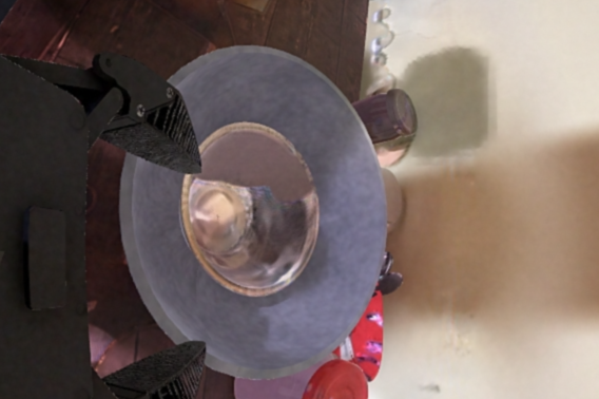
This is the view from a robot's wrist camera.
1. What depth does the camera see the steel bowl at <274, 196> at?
42.8 centimetres
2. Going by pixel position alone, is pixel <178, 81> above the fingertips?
yes
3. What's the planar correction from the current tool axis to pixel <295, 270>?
right: 1.5 centimetres; down: 1.7 centimetres
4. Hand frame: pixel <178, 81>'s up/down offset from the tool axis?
up: 13.0 centimetres
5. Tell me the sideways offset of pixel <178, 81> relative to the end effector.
left: 4.4 centimetres
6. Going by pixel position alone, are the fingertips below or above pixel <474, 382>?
above
